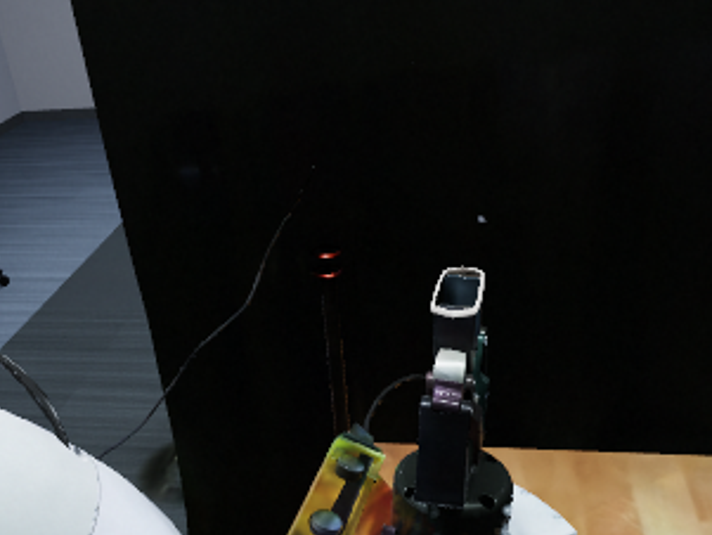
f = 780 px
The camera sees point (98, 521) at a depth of 34.1 cm.
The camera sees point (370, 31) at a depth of 103.7 cm.
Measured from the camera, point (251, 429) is 133.0 cm away.
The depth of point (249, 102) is 108.6 cm.
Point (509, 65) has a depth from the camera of 103.4 cm.
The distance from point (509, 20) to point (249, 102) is 35.5 cm.
